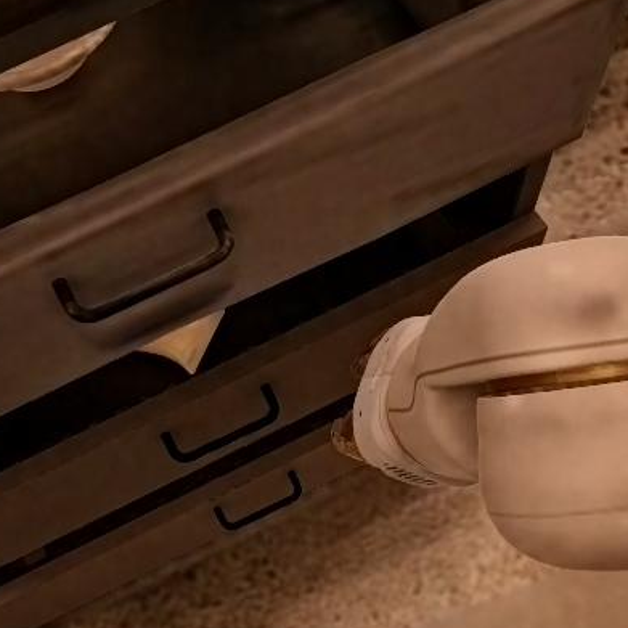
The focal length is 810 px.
Question: Is the spot at (x=69, y=251) at a shallower depth than the spot at (x=196, y=15)?
Options: No | Yes
Answer: Yes

Question: dist the spot at (x=69, y=251) to the spot at (x=57, y=384)?
Options: 0.264 m | 0.130 m
Answer: 0.130 m

Question: Camera-wise, the spot at (x=161, y=349) or the spot at (x=63, y=265), which is closer?
Options: the spot at (x=63, y=265) | the spot at (x=161, y=349)
Answer: the spot at (x=63, y=265)

Question: What depth does the camera see the spot at (x=0, y=106) at?
Options: 0.578 m | 1.986 m | 3.681 m | 1.072 m
Answer: 0.578 m

Question: distance from camera to the spot at (x=98, y=220)?
Options: 0.387 m | 0.228 m
Answer: 0.387 m

